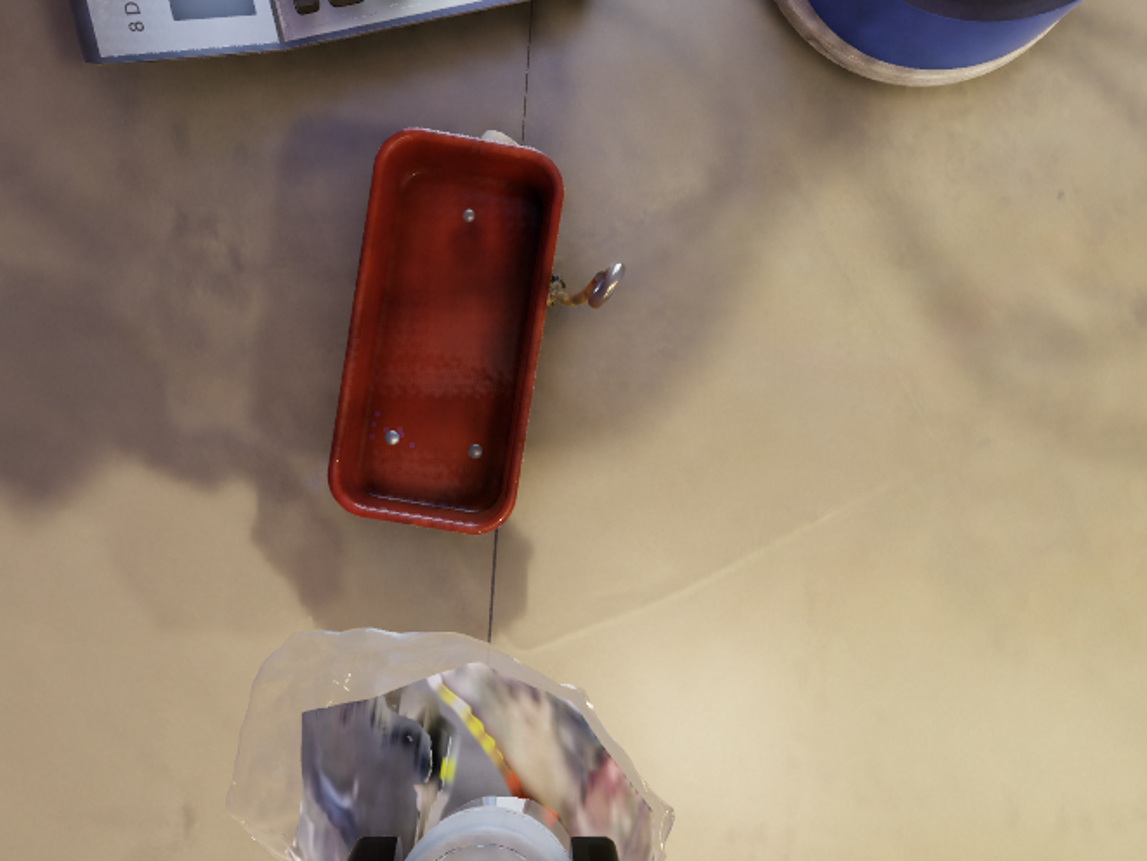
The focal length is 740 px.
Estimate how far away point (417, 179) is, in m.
0.205
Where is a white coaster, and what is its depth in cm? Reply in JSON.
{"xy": [800, 11], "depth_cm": 22.1}
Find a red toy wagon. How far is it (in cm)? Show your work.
Position in the image: (462, 367)
Edge pixels: (452, 531), (511, 138)
Size in pixels = √((511 - 452)² + (531 - 138)²) = 397 px
True size ≈ 10.2 cm
Distance = focal length · true size / size in pixels = 740 · 10.2 / 397 = 19.0 cm
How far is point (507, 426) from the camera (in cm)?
20.9
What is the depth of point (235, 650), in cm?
23.6
